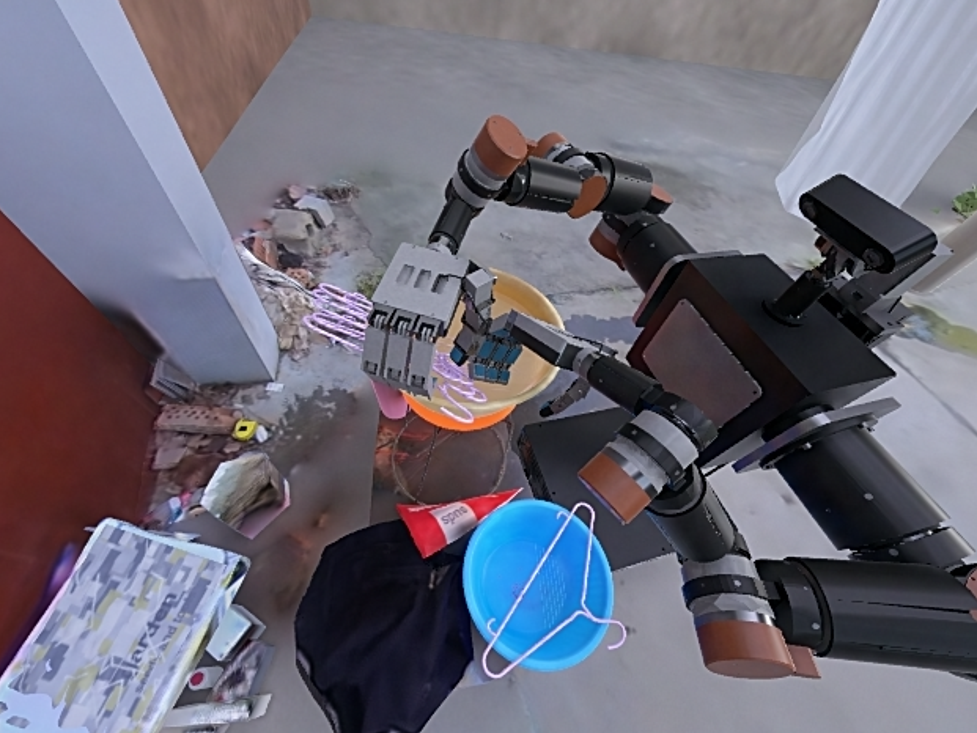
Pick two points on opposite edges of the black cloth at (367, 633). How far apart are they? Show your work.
Actual span ≈ 40.6 cm
Endpoints: (294, 641), (470, 624)
Apparent span = √((470 - 294)² + (641 - 624)²) = 177 px
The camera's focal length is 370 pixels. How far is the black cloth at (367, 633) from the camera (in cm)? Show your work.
Distance from the camera = focal length · actual span / apparent span = 370 · 40.6 / 177 = 84.9 cm
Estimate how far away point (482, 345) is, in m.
0.63
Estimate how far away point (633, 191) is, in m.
0.79
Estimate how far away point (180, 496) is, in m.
1.35
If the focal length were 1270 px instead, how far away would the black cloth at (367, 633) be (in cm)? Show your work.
Distance from the camera = focal length · actual span / apparent span = 1270 · 40.6 / 177 = 291.3 cm
